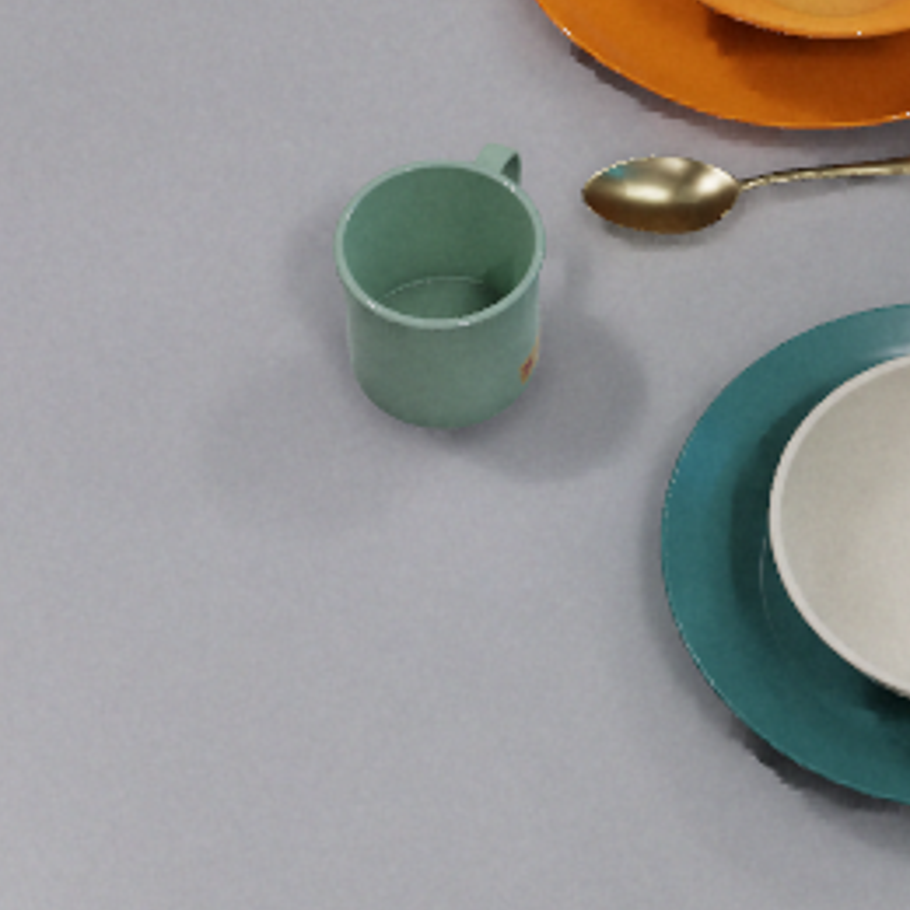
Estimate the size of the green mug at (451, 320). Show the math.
Actual size ≈ 11.5 cm
Edge pixels: (426, 161), (468, 426)
Size in pixels = √((468 - 426)² + (426 - 161)²) = 268 px
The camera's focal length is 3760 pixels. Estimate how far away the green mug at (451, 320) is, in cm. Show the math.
Depth = focal length × actual size / size in pixels = 3760 × 11.5 / 268 = 161.3 cm
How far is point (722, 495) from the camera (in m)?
1.570
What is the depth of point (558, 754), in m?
1.520
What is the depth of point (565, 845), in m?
1.495
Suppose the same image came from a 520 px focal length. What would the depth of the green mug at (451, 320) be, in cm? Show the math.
Depth = focal length × actual size / size in pixels = 520 × 11.5 / 268 = 22.3 cm
